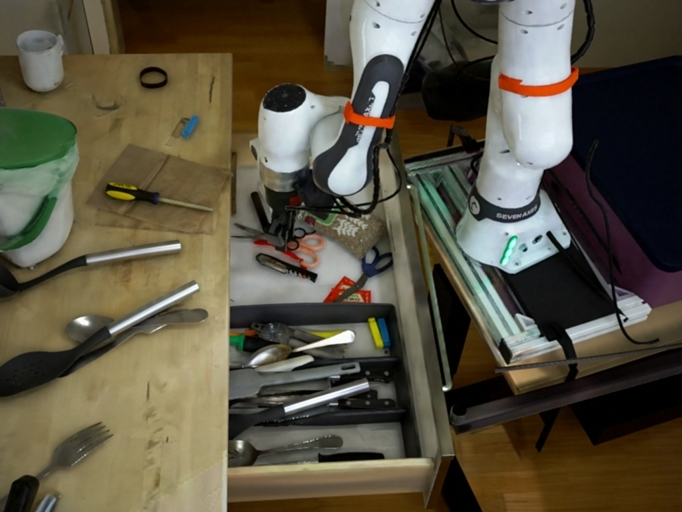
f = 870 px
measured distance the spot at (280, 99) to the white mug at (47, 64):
1.8 feet
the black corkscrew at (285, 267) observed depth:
5.6 feet
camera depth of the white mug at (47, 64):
5.5 feet
